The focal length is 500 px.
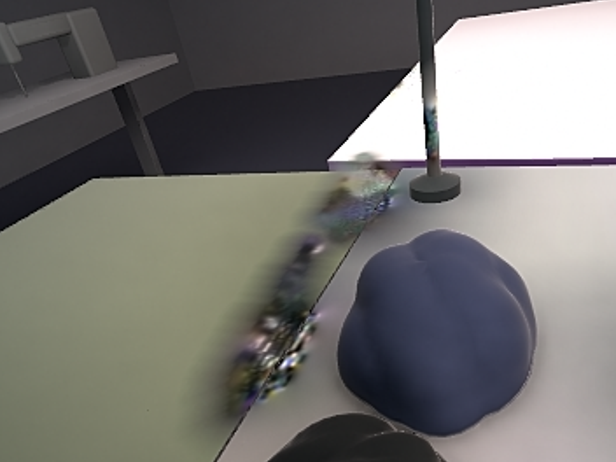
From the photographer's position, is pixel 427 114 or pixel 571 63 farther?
pixel 571 63

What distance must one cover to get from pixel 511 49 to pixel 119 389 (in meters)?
1.154

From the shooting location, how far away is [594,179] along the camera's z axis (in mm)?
551

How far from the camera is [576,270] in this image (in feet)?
1.345

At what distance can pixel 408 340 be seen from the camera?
288mm

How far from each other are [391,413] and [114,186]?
0.701 meters

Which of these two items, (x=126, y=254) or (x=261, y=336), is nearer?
(x=261, y=336)

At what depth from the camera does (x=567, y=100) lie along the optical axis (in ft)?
2.644

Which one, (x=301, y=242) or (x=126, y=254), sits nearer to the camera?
(x=301, y=242)

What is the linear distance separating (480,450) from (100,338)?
34.9cm

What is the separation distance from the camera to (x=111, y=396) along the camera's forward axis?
1.277 ft

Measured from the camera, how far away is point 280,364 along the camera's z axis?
1.239 feet

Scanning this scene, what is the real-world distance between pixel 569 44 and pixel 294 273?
0.979 metres

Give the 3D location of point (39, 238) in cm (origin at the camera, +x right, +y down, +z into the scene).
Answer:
(-36.9, 1.6, 72.2)

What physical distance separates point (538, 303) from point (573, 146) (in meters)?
0.345

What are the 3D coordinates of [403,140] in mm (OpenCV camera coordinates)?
(147, -132, 785)

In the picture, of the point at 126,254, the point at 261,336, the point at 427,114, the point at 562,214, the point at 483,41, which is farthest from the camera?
the point at 483,41

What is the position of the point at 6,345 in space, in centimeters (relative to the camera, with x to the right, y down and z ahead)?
(-28.7, 11.2, 48.8)

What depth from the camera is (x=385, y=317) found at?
30.5 cm

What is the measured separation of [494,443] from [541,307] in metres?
0.140

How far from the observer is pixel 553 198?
52.9 cm

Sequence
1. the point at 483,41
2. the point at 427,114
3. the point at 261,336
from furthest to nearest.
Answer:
the point at 483,41, the point at 427,114, the point at 261,336

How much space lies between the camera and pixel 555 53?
3.597 ft
